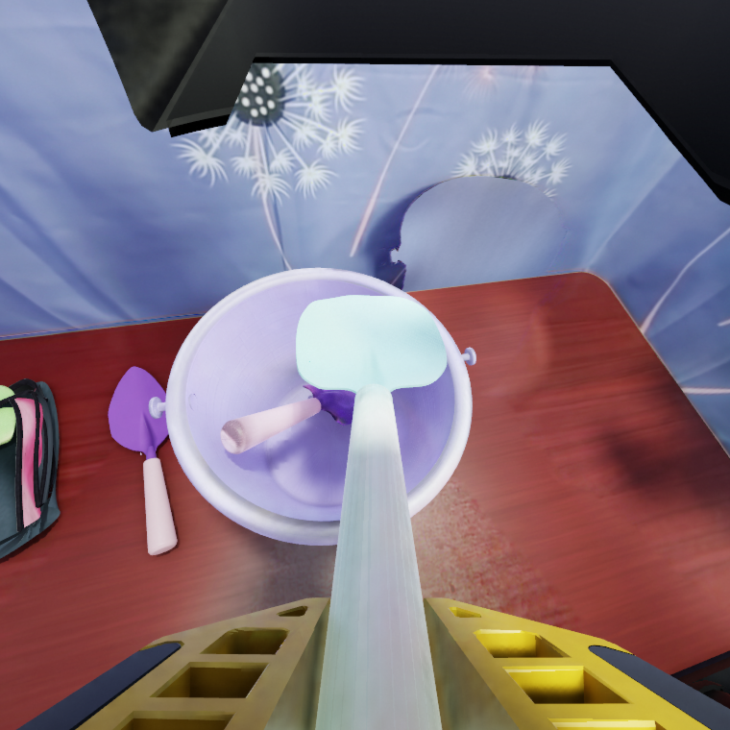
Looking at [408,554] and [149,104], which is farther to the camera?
[408,554]

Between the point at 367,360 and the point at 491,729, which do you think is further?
the point at 367,360

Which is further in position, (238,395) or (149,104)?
(238,395)

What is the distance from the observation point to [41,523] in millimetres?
304

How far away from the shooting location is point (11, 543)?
284 mm

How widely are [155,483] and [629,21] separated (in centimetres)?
40.4

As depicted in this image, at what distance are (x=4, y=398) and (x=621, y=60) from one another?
526 mm

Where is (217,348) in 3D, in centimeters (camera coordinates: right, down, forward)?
(-11.6, -1.3, 24.1)

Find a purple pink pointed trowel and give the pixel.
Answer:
(162, 538)

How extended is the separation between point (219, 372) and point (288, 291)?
88 millimetres

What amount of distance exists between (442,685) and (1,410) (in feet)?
1.600

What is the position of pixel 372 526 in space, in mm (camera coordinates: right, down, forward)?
(2, 38, 71)

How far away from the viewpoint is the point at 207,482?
0.181 metres

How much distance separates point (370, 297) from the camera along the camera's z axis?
0.200 m

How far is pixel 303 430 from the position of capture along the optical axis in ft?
1.212

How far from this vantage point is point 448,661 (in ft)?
0.178

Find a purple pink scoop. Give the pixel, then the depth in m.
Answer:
(255,424), 0.222 m

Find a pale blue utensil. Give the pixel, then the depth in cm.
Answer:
[364, 696], 4.9 cm

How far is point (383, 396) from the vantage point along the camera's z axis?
0.371 ft

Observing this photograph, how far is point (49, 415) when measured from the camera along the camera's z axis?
0.346 meters
